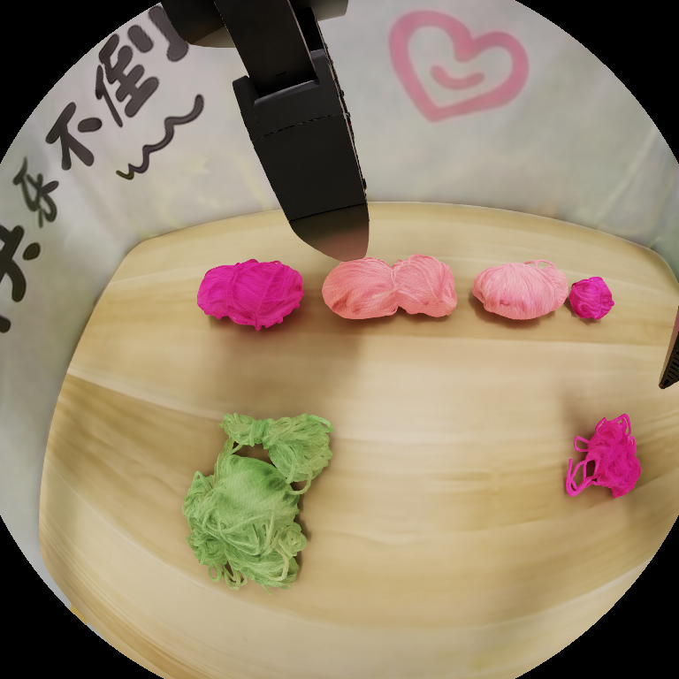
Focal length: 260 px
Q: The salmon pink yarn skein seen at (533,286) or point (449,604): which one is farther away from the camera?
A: The salmon pink yarn skein seen at (533,286), by depth.
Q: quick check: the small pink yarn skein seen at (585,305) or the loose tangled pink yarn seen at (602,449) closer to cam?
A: The loose tangled pink yarn.
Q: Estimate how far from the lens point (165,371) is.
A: I'd say 216 millimetres.
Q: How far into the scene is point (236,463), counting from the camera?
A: Close to 140 millimetres.
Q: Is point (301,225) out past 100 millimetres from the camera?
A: No.
